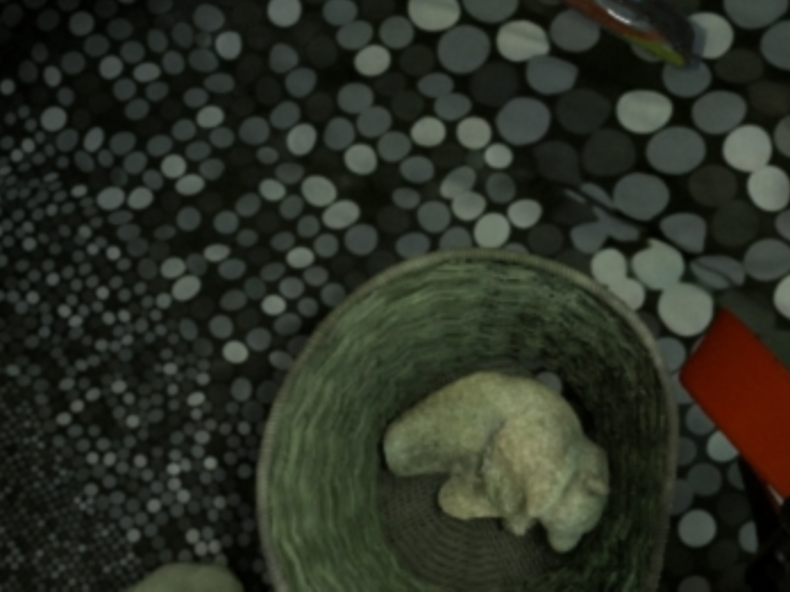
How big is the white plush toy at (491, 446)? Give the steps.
Real size ≈ 17.5 cm
Edge pixels: (399, 415), (610, 488)
Size in pixels = sqrt((610 - 399)^2 + (488 - 415)^2) = 223 px
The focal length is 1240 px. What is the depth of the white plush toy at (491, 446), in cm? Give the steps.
Distance = focal length * real size / size in pixels = 1240 * 17.5 / 223 = 97.3 cm
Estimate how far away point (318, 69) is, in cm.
105.9
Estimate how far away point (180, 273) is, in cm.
102.6
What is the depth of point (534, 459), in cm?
89.4
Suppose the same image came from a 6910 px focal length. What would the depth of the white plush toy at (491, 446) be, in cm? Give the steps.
Distance = focal length * real size / size in pixels = 6910 * 17.5 / 223 = 542.3 cm
